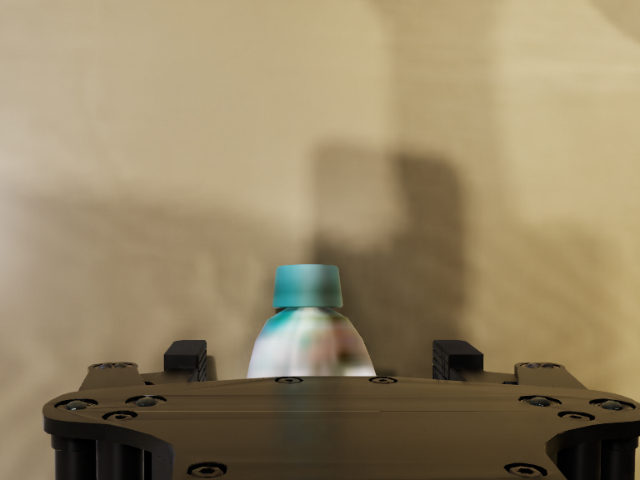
What's the range from the camera to pixel (319, 310)?
181 mm.

Estimate the real-world distance between pixel (282, 473) and pixel (533, 467).
29 mm.

Distance of pixel (319, 310) relative to pixel (56, 455)?
87 mm.

Find the distance between pixel (152, 467) and pixel (182, 410).
12 mm.

